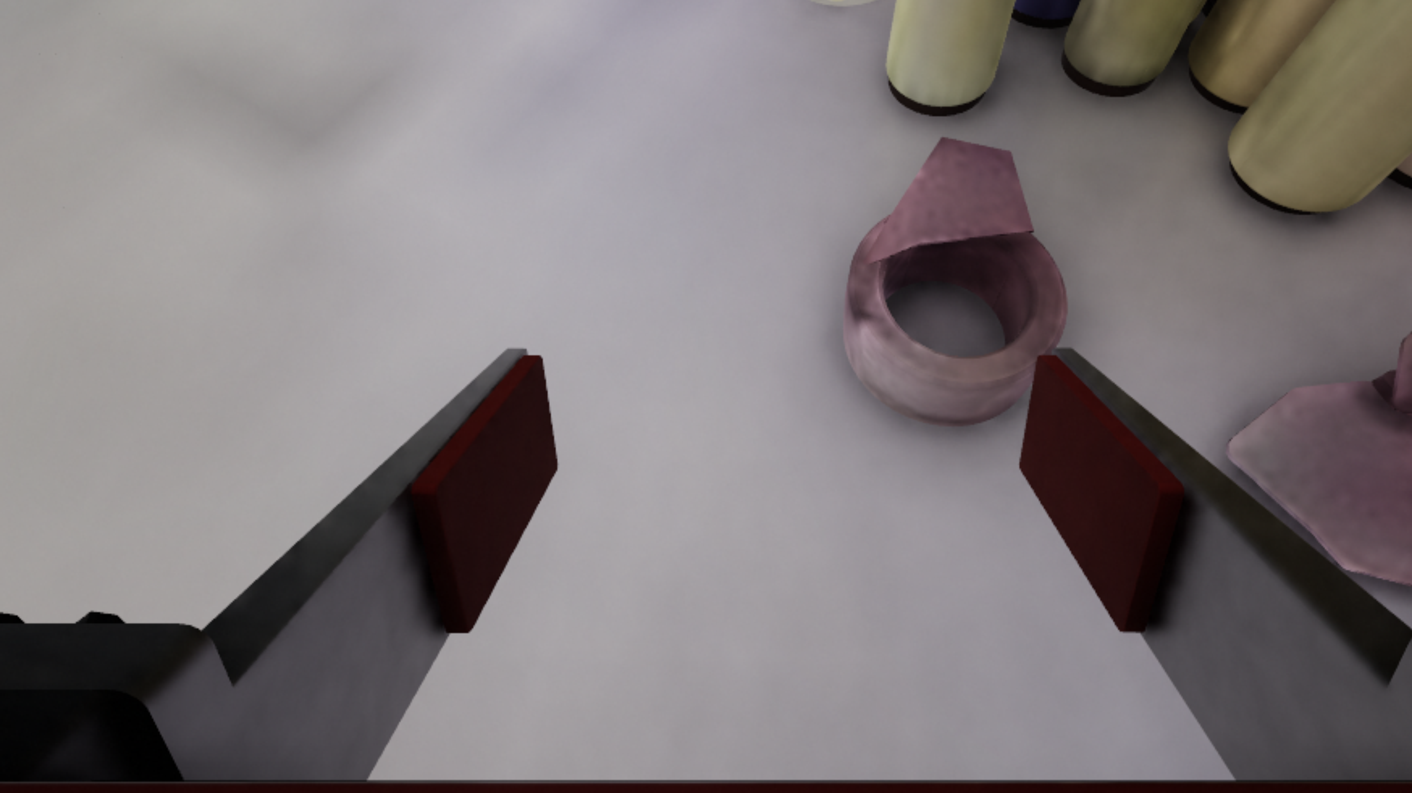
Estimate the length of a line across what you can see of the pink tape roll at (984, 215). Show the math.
Physical size ≈ 7.2 cm
Edge pixels: (878, 399), (1027, 207)
Size in the image = √((1027 − 878)² + (399 − 207)²) = 243 px
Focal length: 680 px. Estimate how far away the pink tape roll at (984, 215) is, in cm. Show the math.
Depth = focal length × physical size ÷ size in the image = 680 × 7.2 ÷ 243 = 20.1 cm
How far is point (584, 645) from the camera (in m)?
0.186
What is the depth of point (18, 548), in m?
0.205
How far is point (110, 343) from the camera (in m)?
0.235
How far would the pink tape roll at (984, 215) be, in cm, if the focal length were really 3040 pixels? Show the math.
Depth = focal length × physical size ÷ size in the image = 3040 × 7.2 ÷ 243 = 90.1 cm
